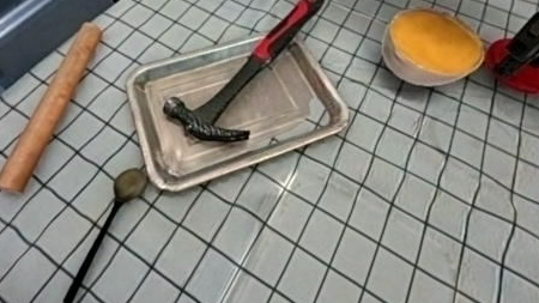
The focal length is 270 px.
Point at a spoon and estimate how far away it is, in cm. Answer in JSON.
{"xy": [128, 179], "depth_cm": 29.0}
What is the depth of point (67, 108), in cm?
34.4
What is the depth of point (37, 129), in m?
0.30
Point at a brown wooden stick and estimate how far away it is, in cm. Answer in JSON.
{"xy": [14, 164], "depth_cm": 28.5}
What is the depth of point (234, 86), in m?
0.33
